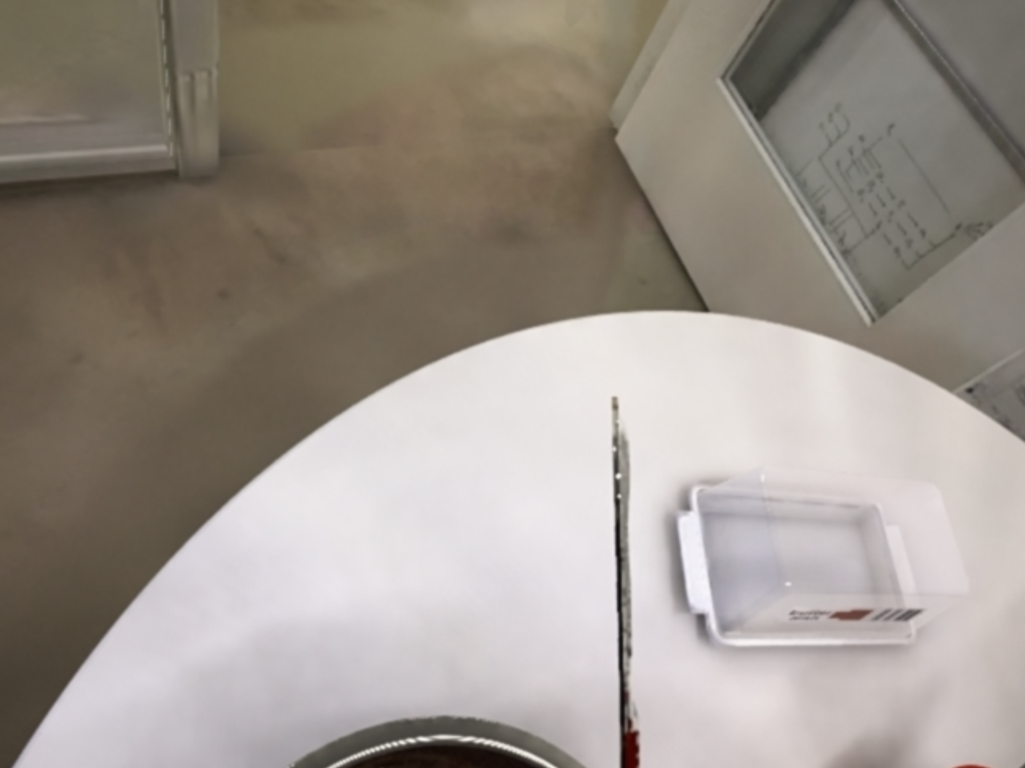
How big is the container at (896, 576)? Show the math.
Physical span ≈ 15.3 cm
Edge pixels: (704, 552), (959, 549)
Apparent span = √((959 − 704)² + (552 − 549)²) = 255 px
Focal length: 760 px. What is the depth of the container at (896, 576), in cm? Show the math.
Distance from the camera = focal length × physical span / apparent span = 760 × 15.3 / 255 = 45.6 cm
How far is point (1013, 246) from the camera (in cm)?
110.1
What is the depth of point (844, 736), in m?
0.461
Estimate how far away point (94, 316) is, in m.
1.140
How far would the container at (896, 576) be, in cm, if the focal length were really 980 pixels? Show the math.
Distance from the camera = focal length × physical span / apparent span = 980 × 15.3 / 255 = 58.8 cm
